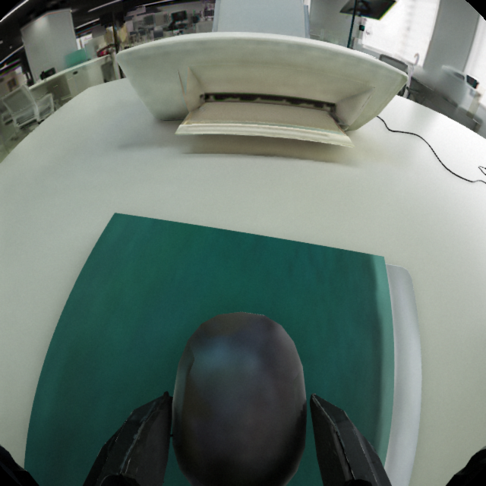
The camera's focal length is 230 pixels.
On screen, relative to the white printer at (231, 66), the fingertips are lower.
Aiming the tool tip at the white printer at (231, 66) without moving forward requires 0.5 inches to the left and 10.9 inches up.
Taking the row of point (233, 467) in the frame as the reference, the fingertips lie above it.
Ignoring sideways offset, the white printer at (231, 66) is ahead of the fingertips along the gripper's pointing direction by 7.5 inches.
